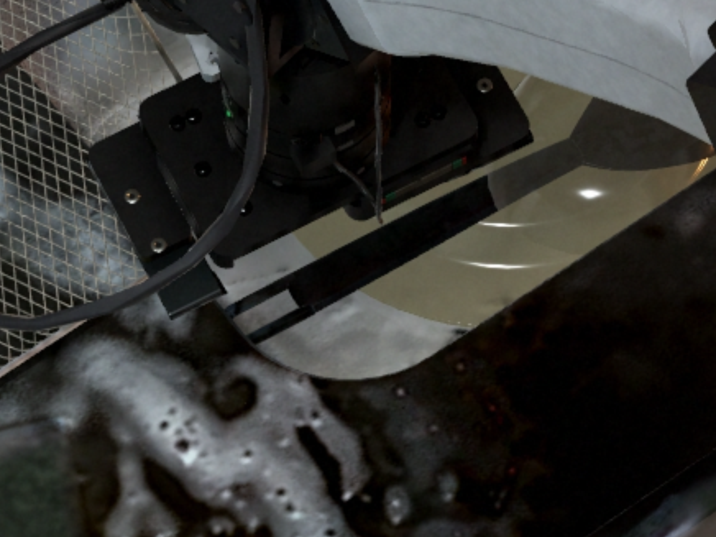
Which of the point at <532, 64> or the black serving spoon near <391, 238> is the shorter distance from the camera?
The point at <532, 64>.

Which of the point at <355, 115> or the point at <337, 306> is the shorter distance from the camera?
The point at <355, 115>.

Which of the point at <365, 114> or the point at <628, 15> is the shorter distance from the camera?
The point at <628, 15>.

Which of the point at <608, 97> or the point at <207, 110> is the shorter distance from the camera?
The point at <608, 97>.

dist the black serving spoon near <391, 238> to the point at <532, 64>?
1.6 ft.

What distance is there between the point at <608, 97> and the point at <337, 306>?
1.8 ft.

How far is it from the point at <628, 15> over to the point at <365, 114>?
0.8 ft.

